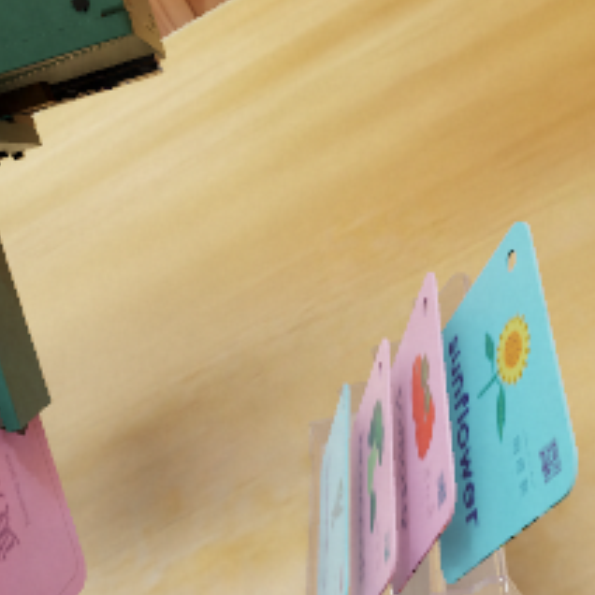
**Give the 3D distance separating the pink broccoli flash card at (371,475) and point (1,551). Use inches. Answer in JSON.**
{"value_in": 4.5}

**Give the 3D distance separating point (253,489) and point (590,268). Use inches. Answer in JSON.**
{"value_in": 7.7}

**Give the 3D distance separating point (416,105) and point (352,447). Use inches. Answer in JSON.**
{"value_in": 10.2}

